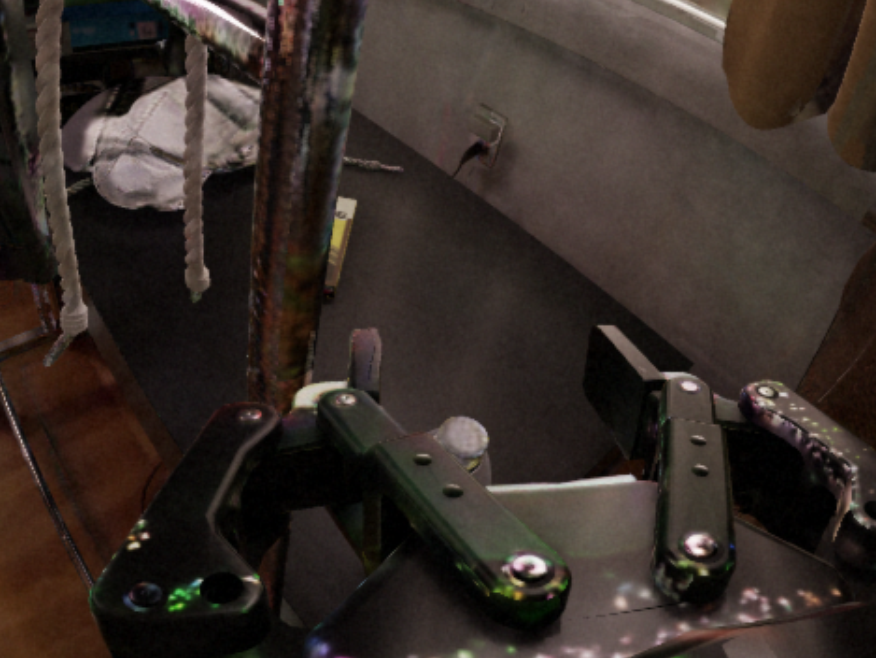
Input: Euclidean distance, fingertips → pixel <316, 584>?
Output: 13.9 in
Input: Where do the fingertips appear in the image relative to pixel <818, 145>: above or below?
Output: below
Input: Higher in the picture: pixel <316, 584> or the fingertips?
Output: the fingertips
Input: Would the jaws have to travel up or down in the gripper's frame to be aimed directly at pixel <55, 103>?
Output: up
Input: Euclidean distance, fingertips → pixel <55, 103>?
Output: 9.0 in
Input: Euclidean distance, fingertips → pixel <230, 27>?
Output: 4.6 in
